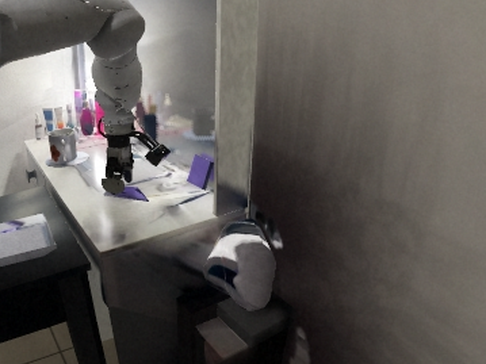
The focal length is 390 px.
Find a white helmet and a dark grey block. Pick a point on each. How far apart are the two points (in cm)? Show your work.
White helmet: at (249, 268), depth ≈ 82.3 cm
Dark grey block: at (252, 324), depth ≈ 83.5 cm
Gap across the image ≈ 12.6 cm
Depth gap = 83.5 - 82.3 = 1.2 cm
Straight-line distance = √(gap across the image² + depth gap²) = √(12.6² + 1.2²) = 12.7 cm
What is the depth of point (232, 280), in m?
0.818
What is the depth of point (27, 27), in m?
0.425
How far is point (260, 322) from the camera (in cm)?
83.9
